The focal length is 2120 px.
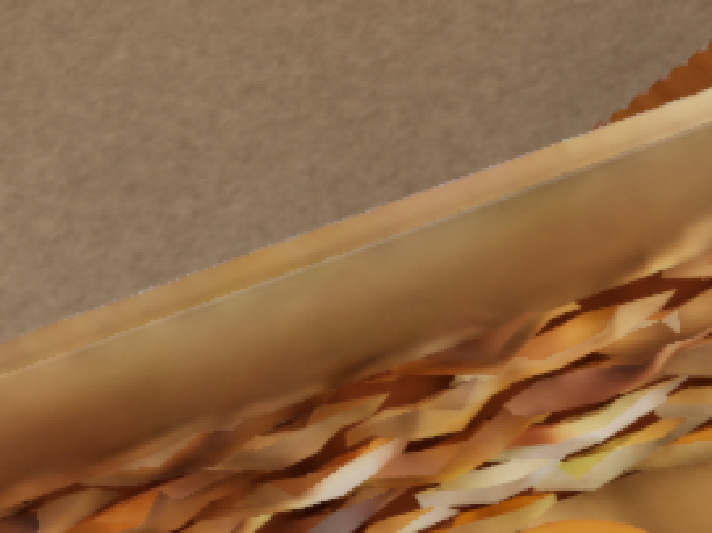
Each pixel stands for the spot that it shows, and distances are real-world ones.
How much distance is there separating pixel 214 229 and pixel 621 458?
1.03m

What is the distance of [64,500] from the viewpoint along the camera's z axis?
0.51m

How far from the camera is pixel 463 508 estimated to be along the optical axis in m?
0.55

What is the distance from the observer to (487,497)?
1.793 ft

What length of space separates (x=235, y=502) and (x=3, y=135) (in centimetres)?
115.1

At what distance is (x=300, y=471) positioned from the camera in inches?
20.61

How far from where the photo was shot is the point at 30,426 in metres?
0.48

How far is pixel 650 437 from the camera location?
550mm

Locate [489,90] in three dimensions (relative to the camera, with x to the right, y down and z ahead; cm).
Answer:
(10.1, -13.2, 158.5)

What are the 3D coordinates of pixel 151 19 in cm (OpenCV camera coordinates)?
(-16.1, -19.5, 167.1)

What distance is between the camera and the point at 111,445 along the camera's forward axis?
0.49 meters

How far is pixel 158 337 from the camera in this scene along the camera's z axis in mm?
471

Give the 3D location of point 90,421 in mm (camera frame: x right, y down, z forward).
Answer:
(-60, 35, 485)

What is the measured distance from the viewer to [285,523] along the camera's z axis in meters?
0.54
